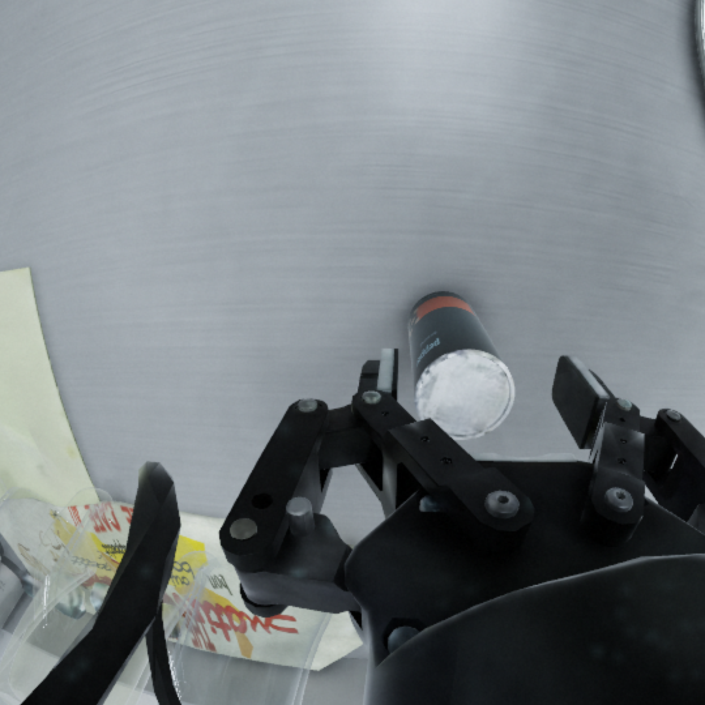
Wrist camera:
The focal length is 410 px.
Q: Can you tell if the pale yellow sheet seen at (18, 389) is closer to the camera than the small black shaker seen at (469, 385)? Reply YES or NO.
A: NO.
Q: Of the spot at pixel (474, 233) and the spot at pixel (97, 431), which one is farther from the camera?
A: The spot at pixel (97, 431).
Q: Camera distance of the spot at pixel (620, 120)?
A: 17.4 centimetres.
